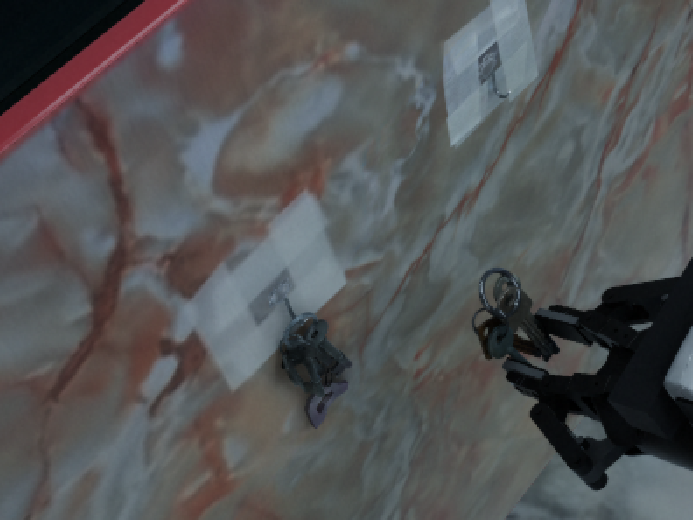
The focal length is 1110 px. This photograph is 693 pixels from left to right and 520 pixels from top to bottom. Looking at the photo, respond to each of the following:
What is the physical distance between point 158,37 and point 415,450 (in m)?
0.559

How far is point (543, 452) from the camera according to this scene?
50.29 inches

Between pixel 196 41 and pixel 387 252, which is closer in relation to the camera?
pixel 196 41

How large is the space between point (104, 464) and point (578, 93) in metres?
0.479

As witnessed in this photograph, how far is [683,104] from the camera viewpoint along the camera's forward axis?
1091mm

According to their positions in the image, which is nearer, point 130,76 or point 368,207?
point 130,76

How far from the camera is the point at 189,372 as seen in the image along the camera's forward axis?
65.8 cm

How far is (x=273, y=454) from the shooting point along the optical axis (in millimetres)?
783

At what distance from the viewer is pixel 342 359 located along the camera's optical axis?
76.2 centimetres

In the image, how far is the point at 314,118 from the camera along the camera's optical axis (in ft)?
2.075

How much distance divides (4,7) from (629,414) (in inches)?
41.98

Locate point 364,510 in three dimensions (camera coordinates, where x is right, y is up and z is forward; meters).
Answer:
(0.016, -0.213, 0.954)

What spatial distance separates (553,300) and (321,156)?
0.477m

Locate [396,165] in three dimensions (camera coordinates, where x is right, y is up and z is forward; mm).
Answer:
(33, 62, 725)

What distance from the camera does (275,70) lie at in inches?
23.10

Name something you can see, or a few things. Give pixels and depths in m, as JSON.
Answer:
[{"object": "keys", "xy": [503, 317], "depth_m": 0.661}]

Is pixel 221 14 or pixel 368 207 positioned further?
pixel 368 207

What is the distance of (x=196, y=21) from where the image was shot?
0.525 meters
